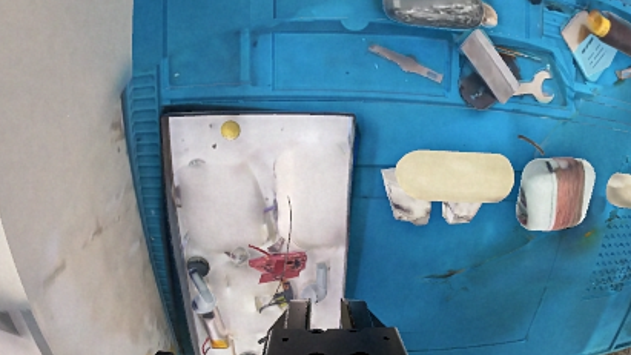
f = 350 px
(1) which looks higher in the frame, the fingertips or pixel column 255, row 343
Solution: the fingertips
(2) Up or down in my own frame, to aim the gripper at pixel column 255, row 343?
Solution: down
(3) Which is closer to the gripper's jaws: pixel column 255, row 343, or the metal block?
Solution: pixel column 255, row 343
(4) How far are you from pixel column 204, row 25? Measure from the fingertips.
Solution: ~16cm
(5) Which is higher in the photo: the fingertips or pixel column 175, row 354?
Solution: the fingertips
